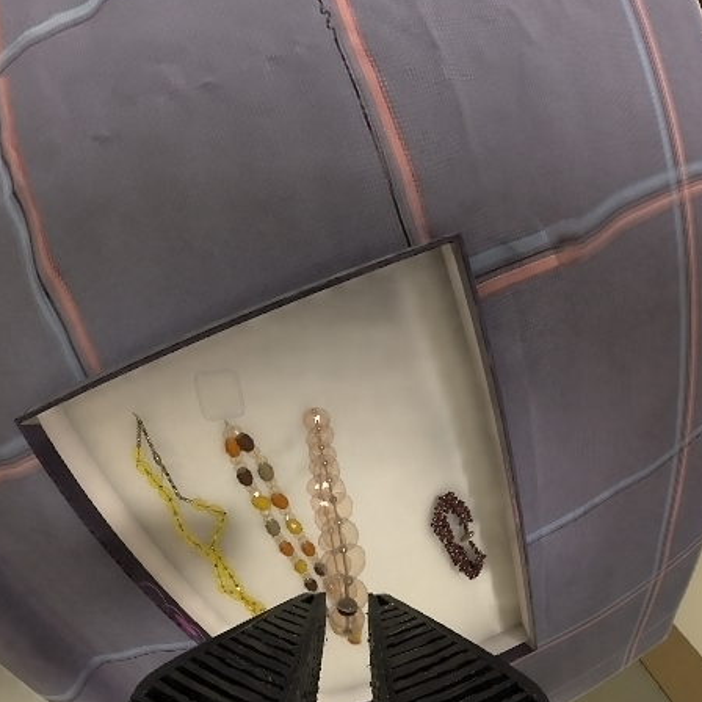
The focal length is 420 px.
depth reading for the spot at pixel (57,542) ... 18.6 cm
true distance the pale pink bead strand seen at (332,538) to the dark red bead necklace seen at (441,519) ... 12.5 cm
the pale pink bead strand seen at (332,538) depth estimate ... 10.2 cm
